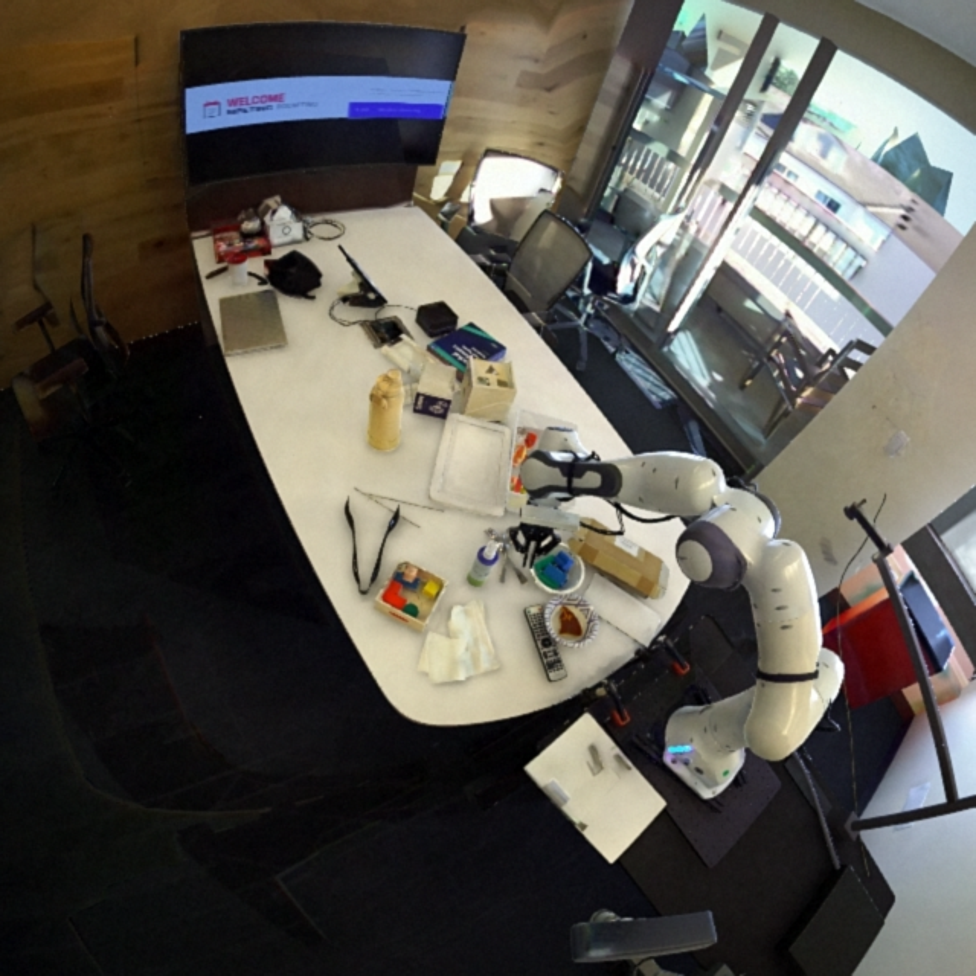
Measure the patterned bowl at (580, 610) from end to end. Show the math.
Real span: about 15.0 cm
Endpoints: (550, 599), (591, 640)
Apparent span = sqrt((591 - 550)^2 + (640 - 599)^2) = 58 px
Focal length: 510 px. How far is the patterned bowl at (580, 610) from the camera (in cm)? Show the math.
Distance from the camera = focal length * real span / apparent span = 510 * 15.0 / 58 = 131.9 cm
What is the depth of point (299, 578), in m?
1.932
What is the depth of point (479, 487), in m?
1.465
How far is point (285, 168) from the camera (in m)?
1.813
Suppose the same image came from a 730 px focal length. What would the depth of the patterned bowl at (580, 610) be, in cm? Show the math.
Distance from the camera = focal length * real span / apparent span = 730 * 15.0 / 58 = 188.8 cm
